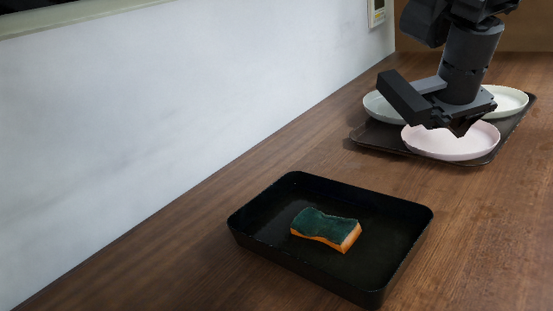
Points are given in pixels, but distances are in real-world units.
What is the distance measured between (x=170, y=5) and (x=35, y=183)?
1.218 feet

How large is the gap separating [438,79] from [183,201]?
1.662 feet

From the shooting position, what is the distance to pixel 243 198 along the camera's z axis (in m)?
0.707

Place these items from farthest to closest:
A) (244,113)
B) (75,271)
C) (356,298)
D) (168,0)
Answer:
1. (244,113)
2. (168,0)
3. (75,271)
4. (356,298)

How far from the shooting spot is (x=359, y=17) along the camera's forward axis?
3.976 ft

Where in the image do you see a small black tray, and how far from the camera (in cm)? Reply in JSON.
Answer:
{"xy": [371, 272], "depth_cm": 48.0}

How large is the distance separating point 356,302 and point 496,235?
0.237 m

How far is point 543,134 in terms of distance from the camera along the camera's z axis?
74.0 centimetres

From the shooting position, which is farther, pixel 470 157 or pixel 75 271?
pixel 470 157

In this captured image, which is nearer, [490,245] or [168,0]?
[490,245]

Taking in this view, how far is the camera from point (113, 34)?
23.15 inches

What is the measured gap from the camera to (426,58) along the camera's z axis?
1.331 meters

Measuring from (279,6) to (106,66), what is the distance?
0.466 m

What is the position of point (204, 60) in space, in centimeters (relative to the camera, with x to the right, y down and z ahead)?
(-14.6, -19.3, 74.0)

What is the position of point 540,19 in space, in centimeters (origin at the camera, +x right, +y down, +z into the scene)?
(83.2, -42.9, 115.5)

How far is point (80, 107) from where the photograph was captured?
56.8 centimetres

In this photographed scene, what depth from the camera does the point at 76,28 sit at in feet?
1.784

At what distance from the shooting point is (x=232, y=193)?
2.383ft
